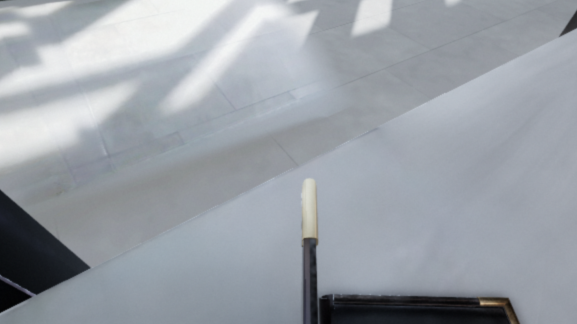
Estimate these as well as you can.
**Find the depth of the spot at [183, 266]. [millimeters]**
260

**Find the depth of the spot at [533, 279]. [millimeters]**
248

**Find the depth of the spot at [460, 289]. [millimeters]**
243

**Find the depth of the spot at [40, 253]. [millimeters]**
312

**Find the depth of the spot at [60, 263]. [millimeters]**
343

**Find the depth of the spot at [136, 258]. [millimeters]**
265

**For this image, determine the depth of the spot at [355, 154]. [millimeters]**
349

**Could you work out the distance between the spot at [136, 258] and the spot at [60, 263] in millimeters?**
146

